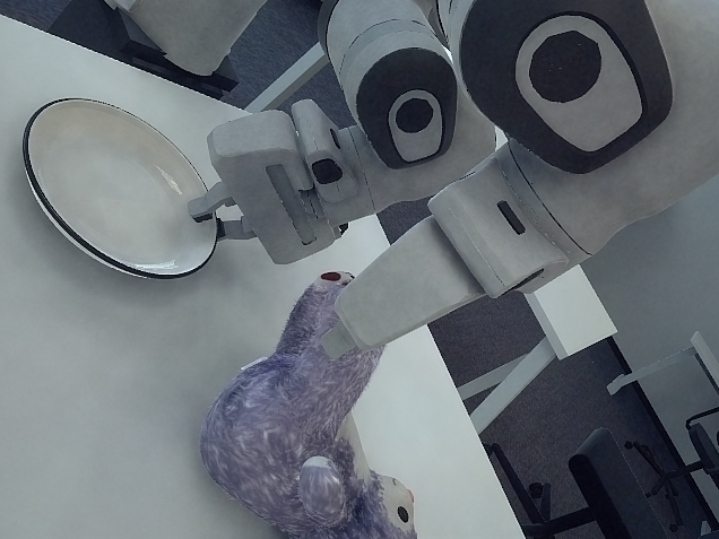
direct distance the white plate at pixel (91,166)–the office chair at pixel (623,504) - 2.099 m.
spatial distance the spot at (599,34) to the spot at (161,198) - 0.442 m.
the spot at (68,501) z-depth - 0.394 m.
